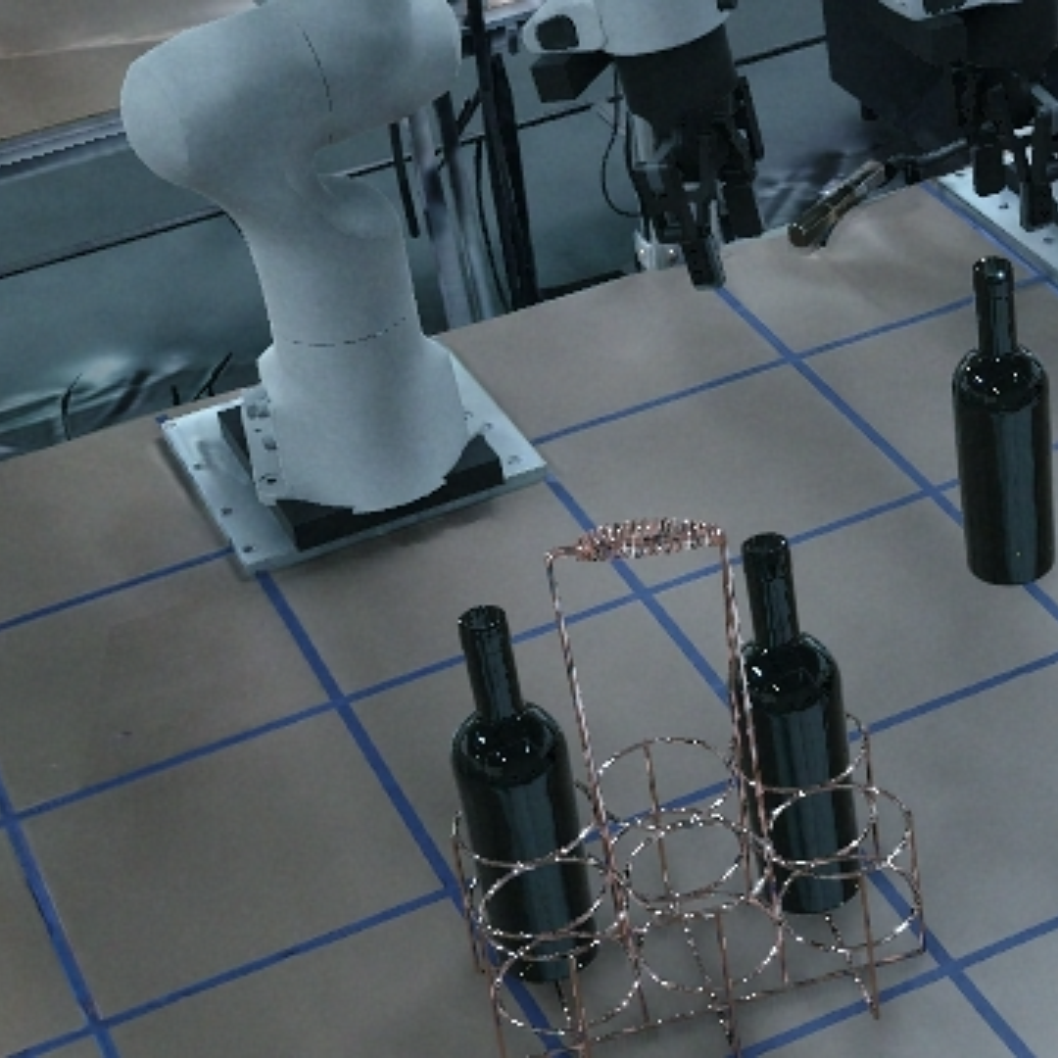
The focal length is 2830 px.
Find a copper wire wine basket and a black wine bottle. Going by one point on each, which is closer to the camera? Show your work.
Copper wire wine basket: pixel (765, 844), depth ≈ 168.0 cm
Black wine bottle: pixel (988, 386), depth ≈ 198.8 cm
Comparison: 168.0 < 198.8
Answer: copper wire wine basket
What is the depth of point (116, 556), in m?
2.22
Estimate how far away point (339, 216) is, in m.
2.06
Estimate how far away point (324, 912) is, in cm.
184.3
